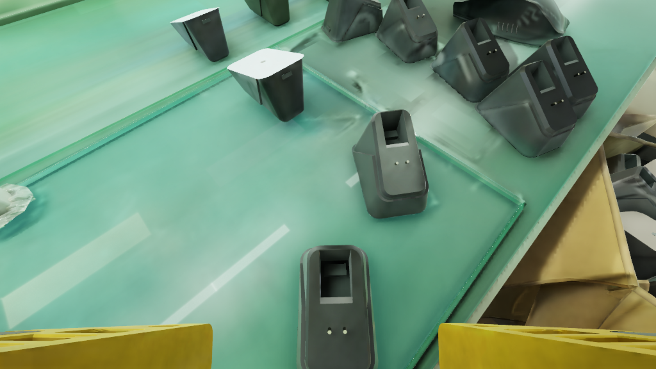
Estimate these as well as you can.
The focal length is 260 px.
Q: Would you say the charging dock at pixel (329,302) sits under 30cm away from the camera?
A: yes
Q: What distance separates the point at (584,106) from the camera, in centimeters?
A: 21.0cm
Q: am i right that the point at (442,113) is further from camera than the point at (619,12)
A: no
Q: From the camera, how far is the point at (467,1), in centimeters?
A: 28.3cm
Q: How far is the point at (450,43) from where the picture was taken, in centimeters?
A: 23.6cm
